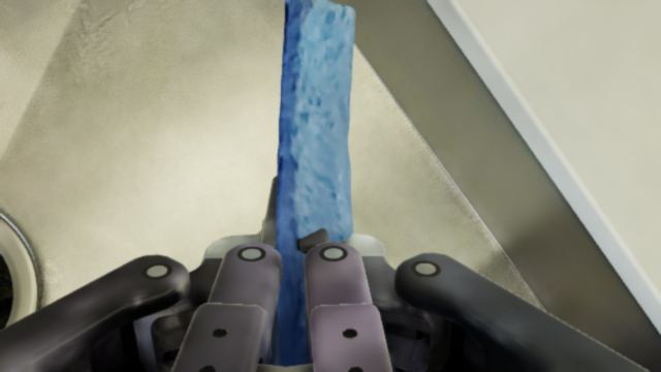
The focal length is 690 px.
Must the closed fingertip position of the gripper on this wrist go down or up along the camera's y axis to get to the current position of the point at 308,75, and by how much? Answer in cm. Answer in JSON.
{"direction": "up", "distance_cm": 3.3}

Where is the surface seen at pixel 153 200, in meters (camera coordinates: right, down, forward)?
(-0.103, 0.009, 0.404)

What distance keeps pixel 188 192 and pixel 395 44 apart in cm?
15.0

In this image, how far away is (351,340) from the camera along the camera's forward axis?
0.365 feet

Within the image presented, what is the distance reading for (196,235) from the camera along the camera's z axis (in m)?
0.408

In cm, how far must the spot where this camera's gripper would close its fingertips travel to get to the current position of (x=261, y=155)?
22.6

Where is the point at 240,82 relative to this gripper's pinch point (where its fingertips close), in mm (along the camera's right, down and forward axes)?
(-45, -67, 218)

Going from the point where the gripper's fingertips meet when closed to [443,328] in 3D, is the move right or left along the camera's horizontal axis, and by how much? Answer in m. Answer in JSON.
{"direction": "right", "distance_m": 0.030}

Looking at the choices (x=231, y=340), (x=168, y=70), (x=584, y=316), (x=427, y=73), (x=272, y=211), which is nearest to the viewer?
(x=231, y=340)

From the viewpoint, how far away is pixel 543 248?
0.355 metres

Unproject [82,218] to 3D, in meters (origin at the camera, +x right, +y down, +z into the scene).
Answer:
(-0.144, 0.019, 0.401)

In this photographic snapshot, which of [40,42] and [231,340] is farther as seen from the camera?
[40,42]

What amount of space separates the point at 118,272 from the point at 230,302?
25 mm

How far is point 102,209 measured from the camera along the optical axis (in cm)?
40.2

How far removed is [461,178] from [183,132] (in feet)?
0.538

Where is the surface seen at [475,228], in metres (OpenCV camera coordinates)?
(0.089, 0.026, 0.424)

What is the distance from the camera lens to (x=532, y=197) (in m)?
0.320

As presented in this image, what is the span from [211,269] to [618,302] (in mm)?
230

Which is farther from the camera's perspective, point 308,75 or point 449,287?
point 308,75

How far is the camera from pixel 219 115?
40.5cm

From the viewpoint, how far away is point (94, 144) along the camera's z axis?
0.399m

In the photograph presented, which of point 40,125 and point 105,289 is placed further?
point 40,125

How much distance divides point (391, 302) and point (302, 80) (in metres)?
0.064

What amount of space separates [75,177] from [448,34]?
0.773ft

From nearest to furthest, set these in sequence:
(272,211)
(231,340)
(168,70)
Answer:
(231,340), (272,211), (168,70)

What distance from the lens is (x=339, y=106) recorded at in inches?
6.89

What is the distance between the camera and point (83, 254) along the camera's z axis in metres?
0.402
